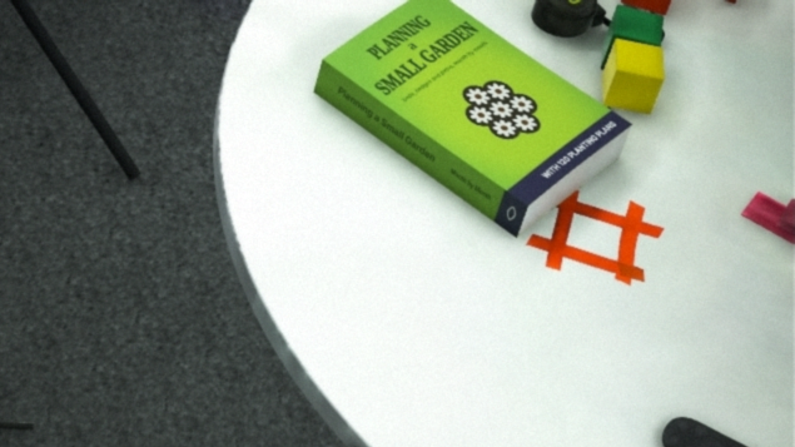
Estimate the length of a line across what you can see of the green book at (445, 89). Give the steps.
True span ≈ 26.3 cm
Opposite edges: (363, 31), (581, 186)
Span in pixels = √((581 − 363)² + (186 − 31)²) = 267 px
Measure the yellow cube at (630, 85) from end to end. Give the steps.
True span ≈ 6.9 cm
Opposite edges: (626, 110), (640, 42)
Span in pixels = √((640 − 626)² + (110 − 42)²) = 69 px
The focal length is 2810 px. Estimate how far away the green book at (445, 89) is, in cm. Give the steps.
Depth = focal length × true span ÷ span in pixels = 2810 × 26.3 ÷ 267 = 276.8 cm
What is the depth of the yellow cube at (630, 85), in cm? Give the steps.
Depth = focal length × true span ÷ span in pixels = 2810 × 6.9 ÷ 69 = 281.0 cm
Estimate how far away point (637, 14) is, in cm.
285.4
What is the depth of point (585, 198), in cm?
271.9
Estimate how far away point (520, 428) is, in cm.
248.9
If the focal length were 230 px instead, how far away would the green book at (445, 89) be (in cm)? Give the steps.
Depth = focal length × true span ÷ span in pixels = 230 × 26.3 ÷ 267 = 22.7 cm
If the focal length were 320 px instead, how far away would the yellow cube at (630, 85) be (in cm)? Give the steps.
Depth = focal length × true span ÷ span in pixels = 320 × 6.9 ÷ 69 = 32.0 cm
